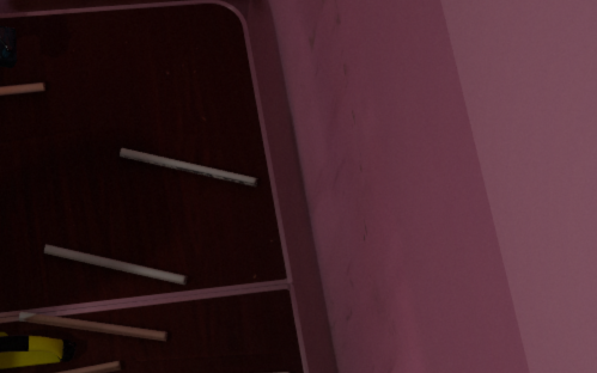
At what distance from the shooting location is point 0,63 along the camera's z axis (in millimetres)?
2215

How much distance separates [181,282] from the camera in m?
2.22

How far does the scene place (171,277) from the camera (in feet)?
7.29

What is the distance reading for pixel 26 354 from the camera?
2.14 m

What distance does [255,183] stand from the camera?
2.31 m

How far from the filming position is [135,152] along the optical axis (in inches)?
90.96
